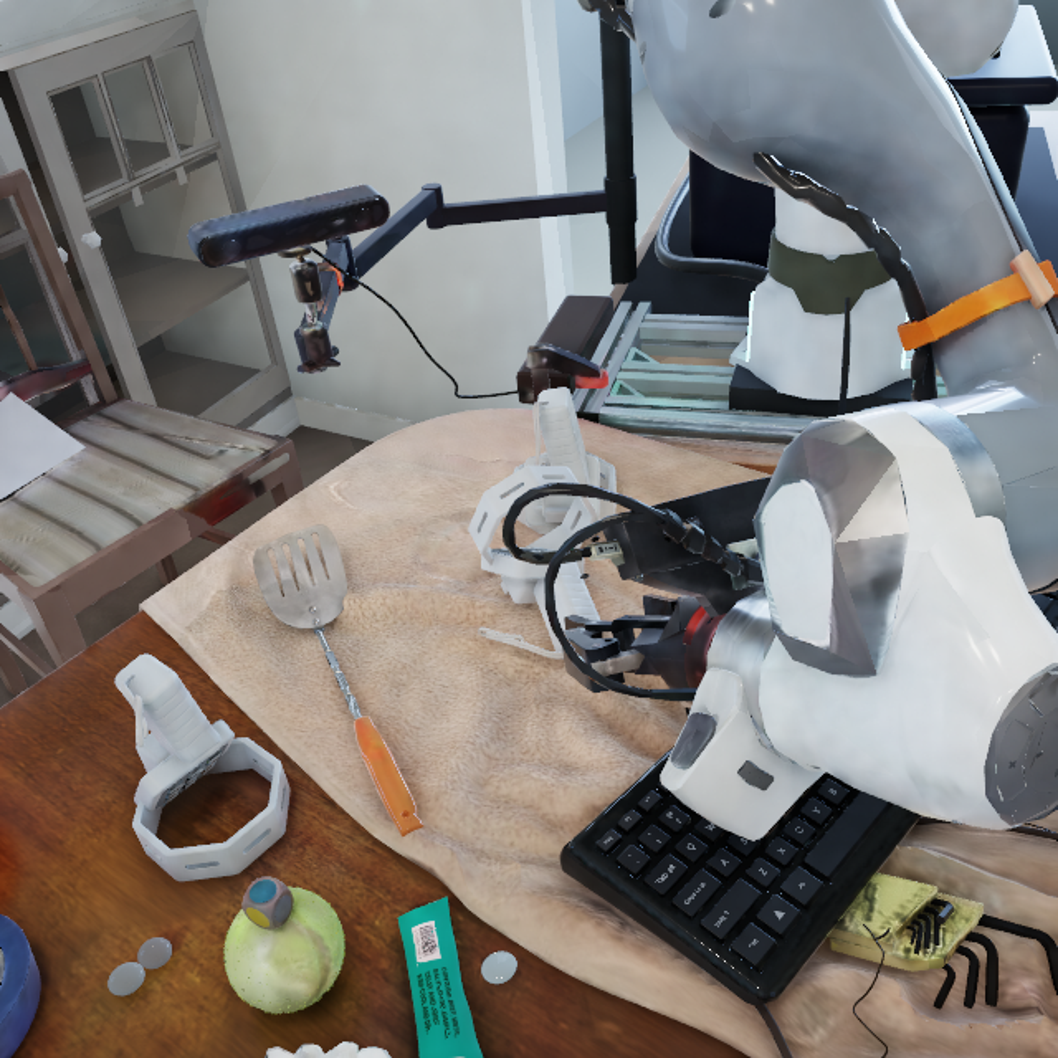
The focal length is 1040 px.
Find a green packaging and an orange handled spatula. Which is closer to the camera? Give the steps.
Green packaging: pixel (447, 1022), depth ≈ 54.5 cm
Orange handled spatula: pixel (321, 604), depth ≈ 82.9 cm
Comparison: 54.5 < 82.9
Answer: green packaging
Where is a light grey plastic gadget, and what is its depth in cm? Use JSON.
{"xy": [190, 736], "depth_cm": 64.5}
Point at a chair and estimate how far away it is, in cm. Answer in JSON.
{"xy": [151, 493], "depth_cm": 163.7}
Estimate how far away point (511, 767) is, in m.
0.69
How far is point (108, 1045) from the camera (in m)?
0.57
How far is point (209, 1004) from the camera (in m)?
0.58
